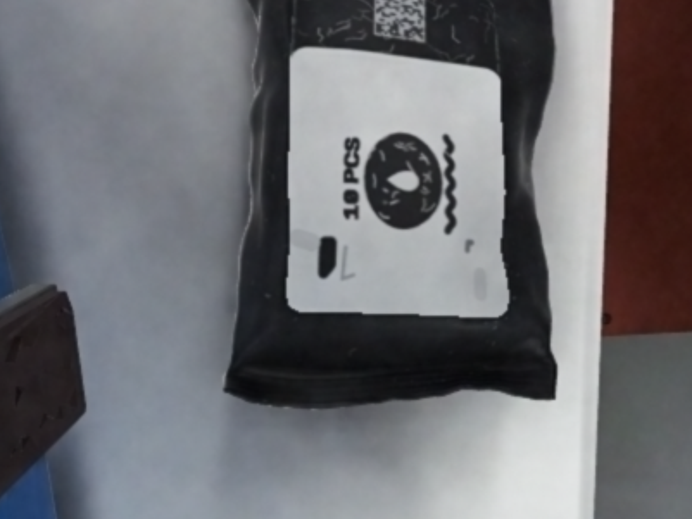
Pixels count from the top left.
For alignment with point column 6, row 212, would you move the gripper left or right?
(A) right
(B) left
B
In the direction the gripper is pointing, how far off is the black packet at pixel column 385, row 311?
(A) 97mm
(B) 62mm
B
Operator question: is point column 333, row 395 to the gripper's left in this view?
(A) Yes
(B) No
A
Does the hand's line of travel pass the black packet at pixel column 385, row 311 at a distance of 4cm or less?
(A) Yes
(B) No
A
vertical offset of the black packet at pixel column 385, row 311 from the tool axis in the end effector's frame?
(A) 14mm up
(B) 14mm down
B
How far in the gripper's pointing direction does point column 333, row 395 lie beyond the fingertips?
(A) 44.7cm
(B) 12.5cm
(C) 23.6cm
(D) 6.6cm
D
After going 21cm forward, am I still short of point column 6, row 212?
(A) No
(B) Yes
A
